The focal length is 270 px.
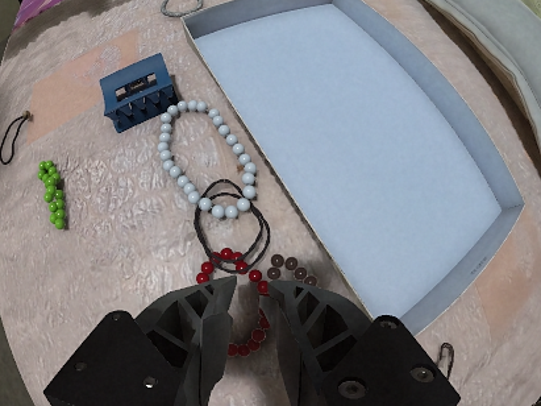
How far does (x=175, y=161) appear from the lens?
0.688 ft

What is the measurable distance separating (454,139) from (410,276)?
0.532 ft

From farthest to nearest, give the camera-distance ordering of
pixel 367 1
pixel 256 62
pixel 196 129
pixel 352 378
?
pixel 367 1 > pixel 256 62 > pixel 196 129 > pixel 352 378

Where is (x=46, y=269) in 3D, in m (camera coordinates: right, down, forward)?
(-0.198, 0.057, 0.173)

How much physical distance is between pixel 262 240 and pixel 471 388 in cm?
25.5

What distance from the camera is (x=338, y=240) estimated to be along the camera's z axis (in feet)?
0.647

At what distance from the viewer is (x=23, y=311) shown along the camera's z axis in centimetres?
15.7

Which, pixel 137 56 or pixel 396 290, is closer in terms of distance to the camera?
pixel 396 290

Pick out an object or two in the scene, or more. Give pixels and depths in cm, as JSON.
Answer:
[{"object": "dark brown bead bracelet", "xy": [275, 259], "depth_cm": 18.2}, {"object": "shallow rectangular tray", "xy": [325, 92], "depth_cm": 23.8}, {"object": "black hair tie", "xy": [209, 255], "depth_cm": 17.9}, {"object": "red bead bracelet", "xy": [256, 336], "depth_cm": 16.3}, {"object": "pale grey pillow", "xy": [515, 45], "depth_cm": 21.8}, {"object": "green bead bracelet", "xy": [57, 206], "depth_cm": 18.1}]

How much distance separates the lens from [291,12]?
0.277 m

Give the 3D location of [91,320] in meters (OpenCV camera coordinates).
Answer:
(-0.142, 0.093, 0.164)

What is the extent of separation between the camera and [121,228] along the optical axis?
18.8 centimetres

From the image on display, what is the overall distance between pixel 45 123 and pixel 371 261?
358 mm

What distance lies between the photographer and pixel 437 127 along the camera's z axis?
0.240 metres

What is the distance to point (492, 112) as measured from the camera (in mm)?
254

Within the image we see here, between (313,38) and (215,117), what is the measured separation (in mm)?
159

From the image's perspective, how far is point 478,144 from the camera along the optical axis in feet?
0.727

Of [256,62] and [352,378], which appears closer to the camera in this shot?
[352,378]
